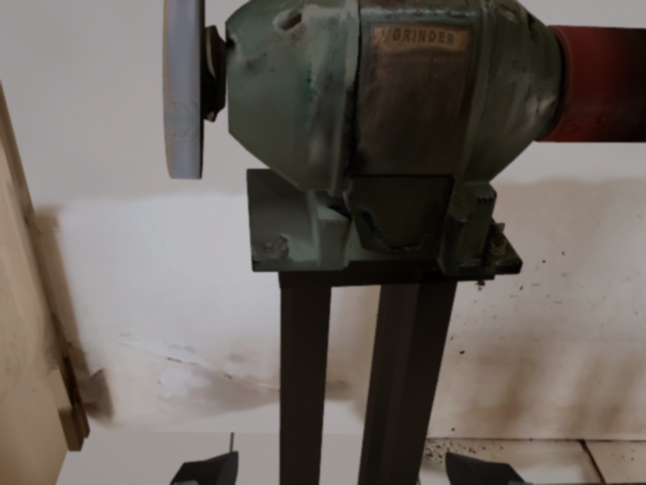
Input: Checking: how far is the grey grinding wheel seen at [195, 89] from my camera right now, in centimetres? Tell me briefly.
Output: The camera is 34.1 centimetres from the grey grinding wheel seen at [195, 89].
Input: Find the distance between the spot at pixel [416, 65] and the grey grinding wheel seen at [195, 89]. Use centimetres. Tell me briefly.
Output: 12.7 centimetres
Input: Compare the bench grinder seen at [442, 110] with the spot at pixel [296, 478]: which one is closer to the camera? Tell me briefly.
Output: That would be the bench grinder seen at [442, 110].
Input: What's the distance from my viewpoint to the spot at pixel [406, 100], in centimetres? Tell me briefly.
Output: About 36.9 centimetres.
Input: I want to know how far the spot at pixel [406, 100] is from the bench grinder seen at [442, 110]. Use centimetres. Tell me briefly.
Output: 2.4 centimetres
